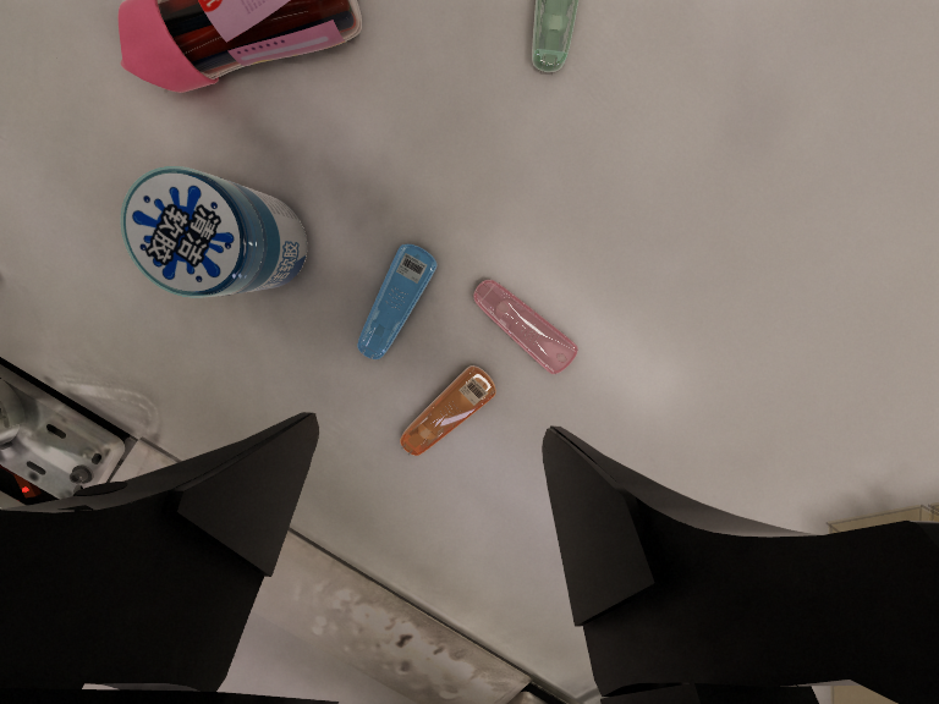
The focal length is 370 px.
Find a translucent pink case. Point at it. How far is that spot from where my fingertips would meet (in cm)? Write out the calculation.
Where the fingertips would meet: pixel (431, 415), depth ≈ 14.0 cm
Translucent pink case: pixel (530, 323), depth ≈ 26.3 cm
Forward = object depth - fingertip depth = 26.3 - 14.0 = 12.3 cm
Right of the fingertips ≈ 5.7 cm
Down from the fingertips ≈ -4.4 cm
Distance = sqrt(forward^2 + right^2 + down^2) = sqrt(12.3^2 + 5.7^2 + (-4.4)^2) = 14.3 cm
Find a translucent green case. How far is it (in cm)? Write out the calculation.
Pixel: (556, 34)
Edges: (534, 27), (573, 30)
Apparent size = sqrt((573 - 534)^2 + (30 - 27)^2) = 39 px
Physical size ≈ 2.3 cm
Distance = focal length * physical size / apparent size = 370 * 2.3 / 39 = 21.8 cm
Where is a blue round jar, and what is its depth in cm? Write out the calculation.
Pixel: (279, 218)
Edges: (264, 194), (266, 289)
Apparent size = sqrt((266 - 264)^2 + (289 - 194)^2) = 95 px
Physical size ≈ 5.8 cm
Distance = focal length * physical size / apparent size = 370 * 5.8 / 95 = 22.6 cm
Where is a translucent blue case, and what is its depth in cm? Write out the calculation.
Pixel: (412, 280)
Edges: (371, 350), (422, 248)
Apparent size = sqrt((422 - 371)^2 + (350 - 248)^2) = 114 px
Physical size ≈ 8.2 cm
Distance = focal length * physical size / apparent size = 370 * 8.2 / 114 = 26.6 cm
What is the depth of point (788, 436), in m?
0.296
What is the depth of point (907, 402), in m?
0.289
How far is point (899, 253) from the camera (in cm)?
26.3
